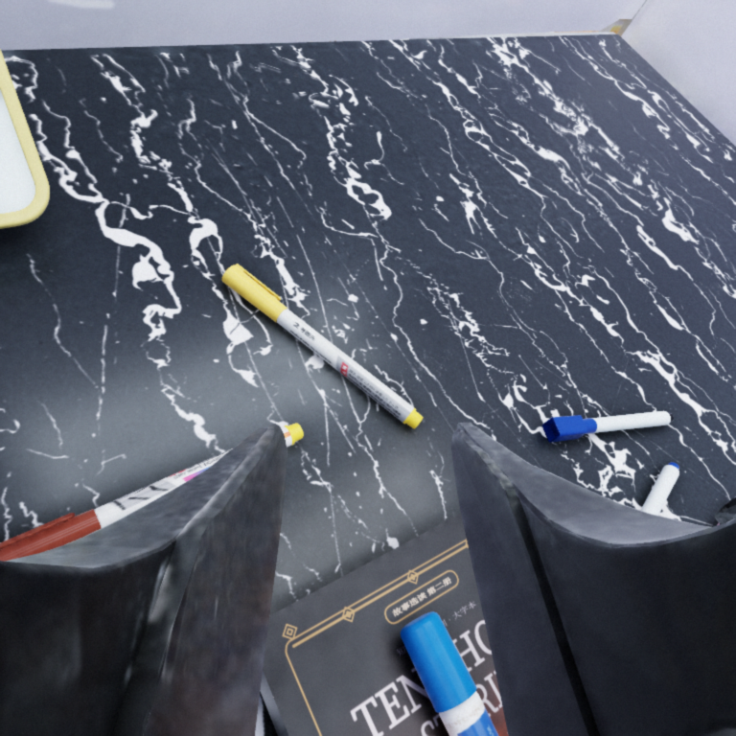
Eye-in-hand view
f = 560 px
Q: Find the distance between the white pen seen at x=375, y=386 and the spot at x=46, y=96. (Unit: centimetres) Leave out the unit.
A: 28.4
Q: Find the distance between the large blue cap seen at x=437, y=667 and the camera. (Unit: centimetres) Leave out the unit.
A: 21.6
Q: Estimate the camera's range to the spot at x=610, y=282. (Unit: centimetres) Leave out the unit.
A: 45.3
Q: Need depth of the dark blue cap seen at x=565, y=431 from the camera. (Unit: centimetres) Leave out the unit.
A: 33.8
